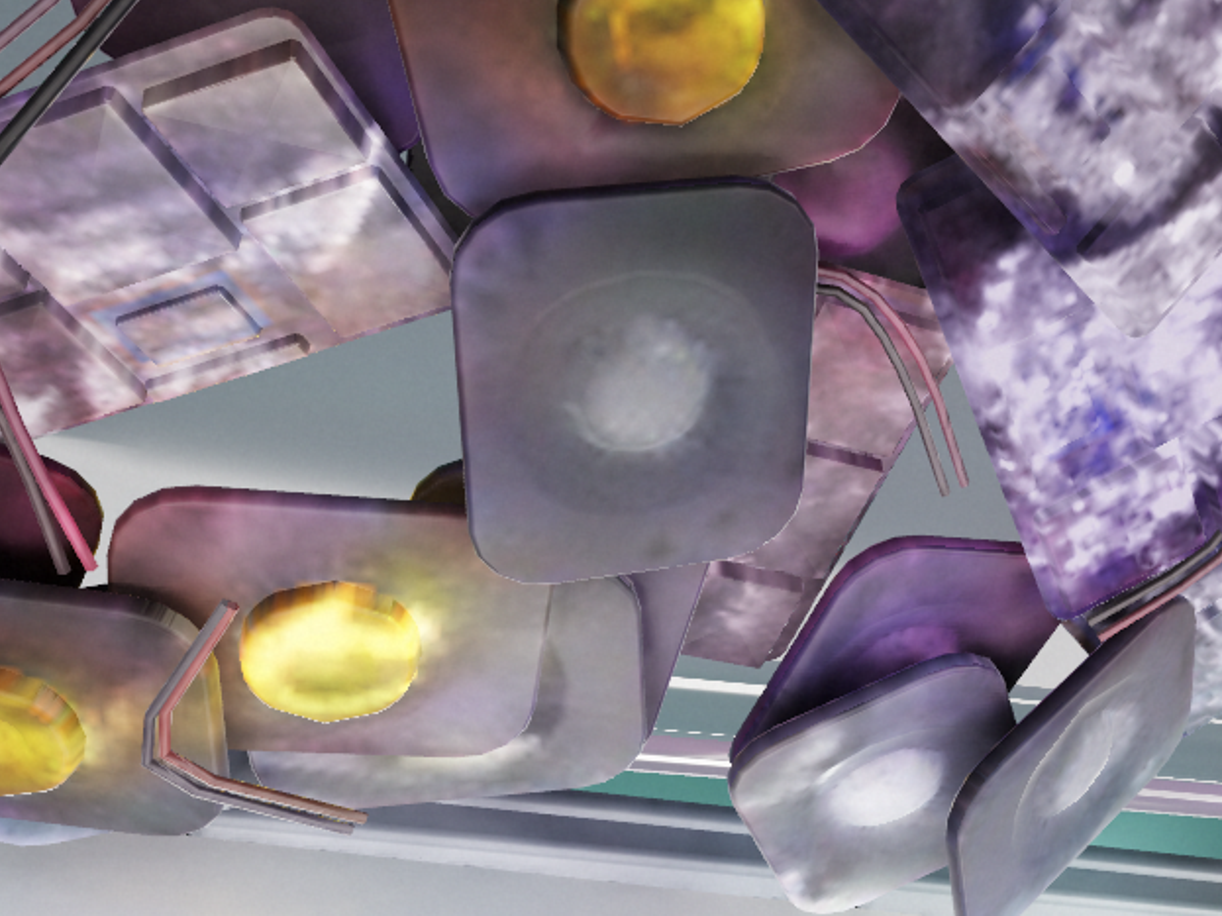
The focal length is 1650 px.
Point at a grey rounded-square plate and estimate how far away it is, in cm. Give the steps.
Location: (677, 381)
Opposite edges: (457, 393), (811, 366)
Apparent span = √((811 - 457)² + (393 - 366)²) = 355 px
Actual span ≈ 3.8 cm
Distance = focal length · actual span / apparent span = 1650 · 3.8 / 355 = 17.7 cm
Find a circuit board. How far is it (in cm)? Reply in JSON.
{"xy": [1113, 140], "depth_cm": 18.0}
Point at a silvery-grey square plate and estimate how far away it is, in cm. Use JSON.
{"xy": [865, 760], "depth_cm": 21.5}
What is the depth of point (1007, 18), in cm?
16.6
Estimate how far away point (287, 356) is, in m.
0.181
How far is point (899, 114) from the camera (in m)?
0.186
